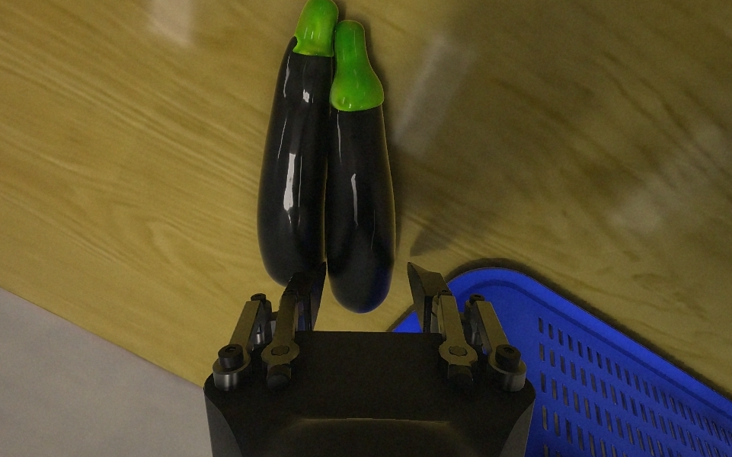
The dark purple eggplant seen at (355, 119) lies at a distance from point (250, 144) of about 0.083 m.
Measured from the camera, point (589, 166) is 0.165 m away.
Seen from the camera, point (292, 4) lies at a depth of 0.156 m.
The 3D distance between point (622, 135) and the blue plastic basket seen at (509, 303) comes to 0.106 m.
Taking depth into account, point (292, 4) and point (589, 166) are 0.172 m apart.
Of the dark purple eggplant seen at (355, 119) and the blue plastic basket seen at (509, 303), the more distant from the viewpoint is the blue plastic basket.
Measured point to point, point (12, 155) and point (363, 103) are 0.292 m apart.
